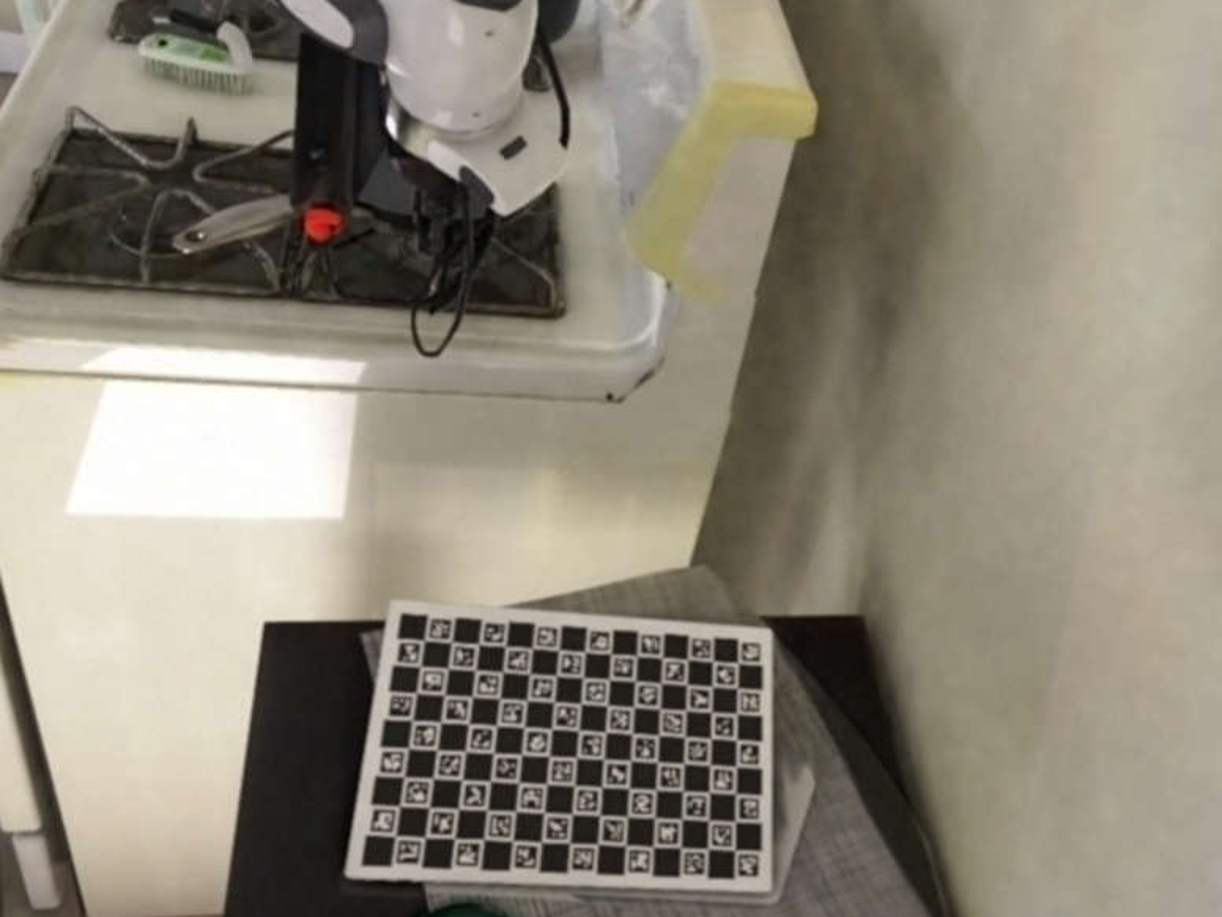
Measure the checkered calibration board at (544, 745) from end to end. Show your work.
Physical span ≈ 29.8 cm
Opposite edges: (367, 739), (773, 753)
Span in the image = √((773 − 367)² + (753 − 739)²) = 406 px
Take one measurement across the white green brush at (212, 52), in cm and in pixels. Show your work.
Physical span ≈ 10.6 cm
Opposite edges: (148, 37), (253, 63)
Span in the image = √((253 − 148)² + (63 − 37)²) = 108 px
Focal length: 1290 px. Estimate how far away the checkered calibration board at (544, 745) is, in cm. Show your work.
Depth = focal length × physical span / span in the image = 1290 × 29.8 / 406 = 94.7 cm
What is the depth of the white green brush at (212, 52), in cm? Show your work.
Depth = focal length × physical span / span in the image = 1290 × 10.6 / 108 = 126.6 cm
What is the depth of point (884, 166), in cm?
121.6
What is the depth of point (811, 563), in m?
1.358
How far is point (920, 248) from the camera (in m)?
1.113
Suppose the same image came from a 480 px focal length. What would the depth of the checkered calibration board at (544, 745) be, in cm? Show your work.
Depth = focal length × physical span / span in the image = 480 × 29.8 / 406 = 35.2 cm
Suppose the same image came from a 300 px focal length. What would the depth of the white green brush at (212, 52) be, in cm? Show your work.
Depth = focal length × physical span / span in the image = 300 × 10.6 / 108 = 29.4 cm
